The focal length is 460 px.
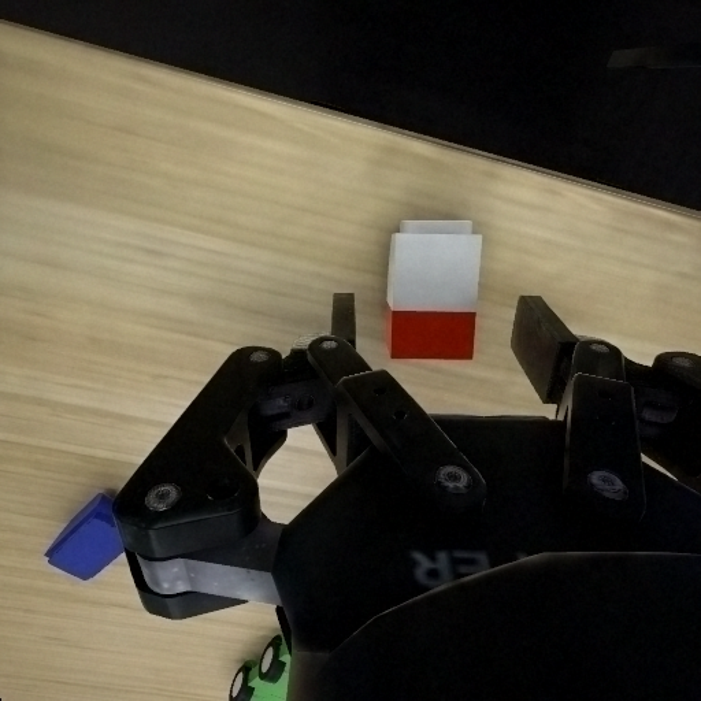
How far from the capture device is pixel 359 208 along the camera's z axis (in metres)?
0.186

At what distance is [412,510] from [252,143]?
15.1 centimetres

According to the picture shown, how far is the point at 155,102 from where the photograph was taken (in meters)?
0.167

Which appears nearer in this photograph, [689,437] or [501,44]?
[689,437]

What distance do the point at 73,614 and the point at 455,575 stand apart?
39.2 cm

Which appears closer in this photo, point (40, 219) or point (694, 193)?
point (40, 219)

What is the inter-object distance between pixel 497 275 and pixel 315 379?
11.6 centimetres

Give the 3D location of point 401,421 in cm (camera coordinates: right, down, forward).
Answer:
(1.0, 1.4, 8.8)

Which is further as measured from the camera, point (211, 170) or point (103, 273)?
point (103, 273)

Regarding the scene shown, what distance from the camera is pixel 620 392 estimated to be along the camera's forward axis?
0.098 meters

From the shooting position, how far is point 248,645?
1.191 feet

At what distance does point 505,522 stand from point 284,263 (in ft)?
0.493

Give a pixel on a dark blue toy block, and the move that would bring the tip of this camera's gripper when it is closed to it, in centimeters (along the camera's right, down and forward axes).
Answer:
(95,552), offset (-18.0, 13.1, 9.4)

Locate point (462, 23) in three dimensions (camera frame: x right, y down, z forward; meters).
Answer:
(0.216, -0.631, 0.882)

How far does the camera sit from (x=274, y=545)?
79 mm

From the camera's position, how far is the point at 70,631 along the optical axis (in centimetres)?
35.7

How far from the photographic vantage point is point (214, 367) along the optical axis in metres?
0.227

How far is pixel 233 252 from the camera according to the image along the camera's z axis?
0.197m
